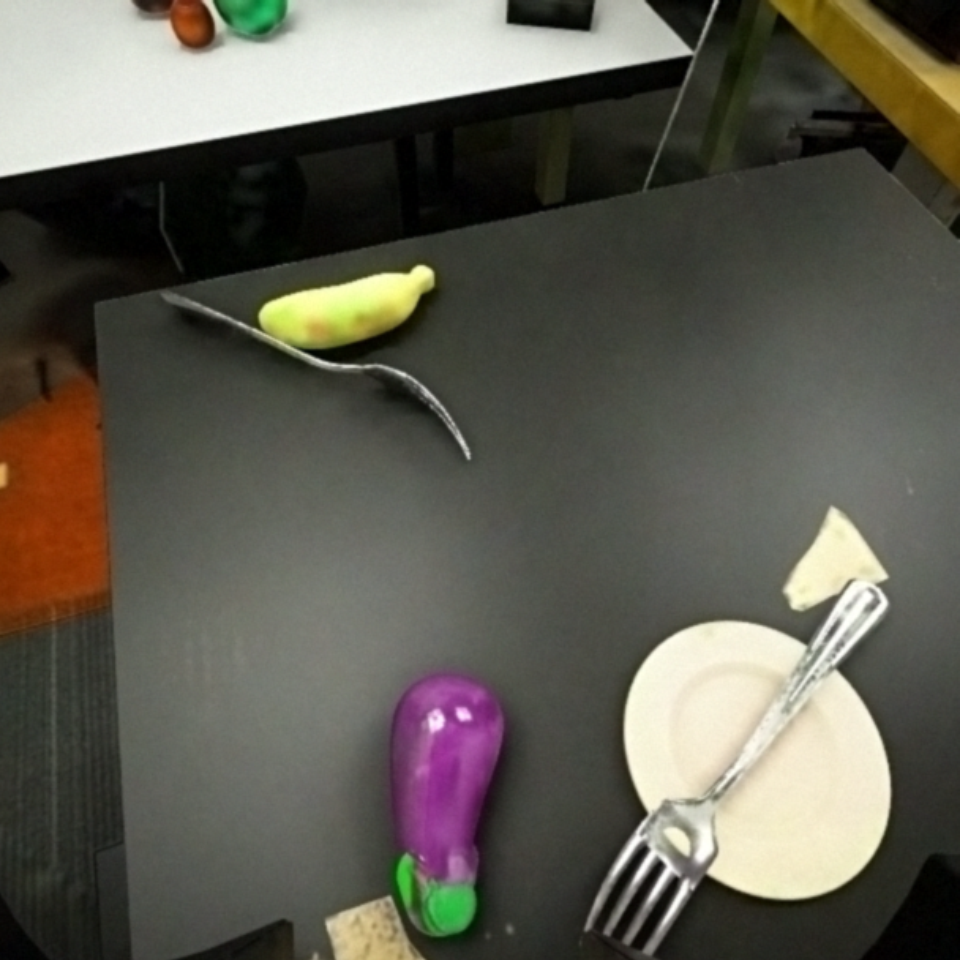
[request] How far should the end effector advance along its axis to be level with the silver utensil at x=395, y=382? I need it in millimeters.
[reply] 213 mm
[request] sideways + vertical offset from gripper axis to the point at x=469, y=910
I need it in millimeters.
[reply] right 8 mm, down 48 mm
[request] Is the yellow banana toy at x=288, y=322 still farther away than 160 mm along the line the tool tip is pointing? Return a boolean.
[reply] true
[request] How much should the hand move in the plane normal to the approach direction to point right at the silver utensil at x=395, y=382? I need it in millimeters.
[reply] left 26 mm, up 101 mm
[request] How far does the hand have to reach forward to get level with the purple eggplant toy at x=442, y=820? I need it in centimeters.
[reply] 6.0 cm
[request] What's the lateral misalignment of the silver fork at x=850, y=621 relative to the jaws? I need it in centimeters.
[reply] right 16.4 cm
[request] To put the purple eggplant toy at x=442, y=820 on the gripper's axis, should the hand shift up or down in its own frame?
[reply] down
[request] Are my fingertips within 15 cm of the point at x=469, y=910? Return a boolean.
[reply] true
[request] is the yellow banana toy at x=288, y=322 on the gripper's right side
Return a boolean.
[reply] false
